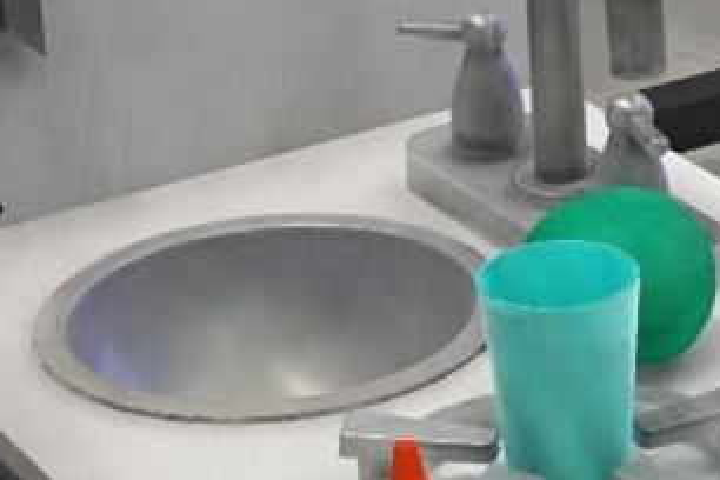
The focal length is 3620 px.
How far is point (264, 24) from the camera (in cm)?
136.1
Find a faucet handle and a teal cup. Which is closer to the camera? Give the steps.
Faucet handle: pixel (474, 125), depth ≈ 132.5 cm
Teal cup: pixel (537, 375), depth ≈ 107.3 cm
Depths: 107.3 < 132.5
Answer: teal cup
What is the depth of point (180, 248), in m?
1.31
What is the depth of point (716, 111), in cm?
244.0
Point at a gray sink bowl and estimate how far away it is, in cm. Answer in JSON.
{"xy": [245, 318], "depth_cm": 132.2}
